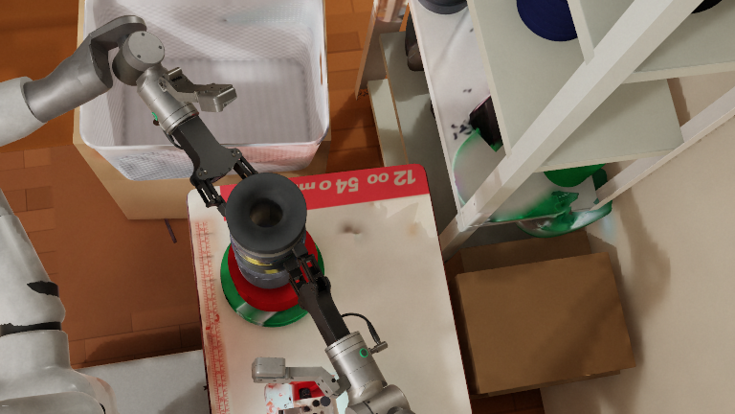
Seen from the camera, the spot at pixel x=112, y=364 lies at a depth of 2.12 metres.
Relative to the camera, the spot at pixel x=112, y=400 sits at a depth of 1.23 metres.
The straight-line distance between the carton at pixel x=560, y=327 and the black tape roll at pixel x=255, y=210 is 0.86 metres.
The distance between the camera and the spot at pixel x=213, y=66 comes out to 1.91 metres.
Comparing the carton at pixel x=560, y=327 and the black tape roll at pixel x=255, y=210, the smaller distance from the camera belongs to the black tape roll.
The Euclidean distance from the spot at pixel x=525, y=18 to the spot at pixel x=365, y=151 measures 1.24 metres.
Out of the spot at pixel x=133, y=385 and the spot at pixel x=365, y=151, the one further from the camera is the spot at pixel x=365, y=151.
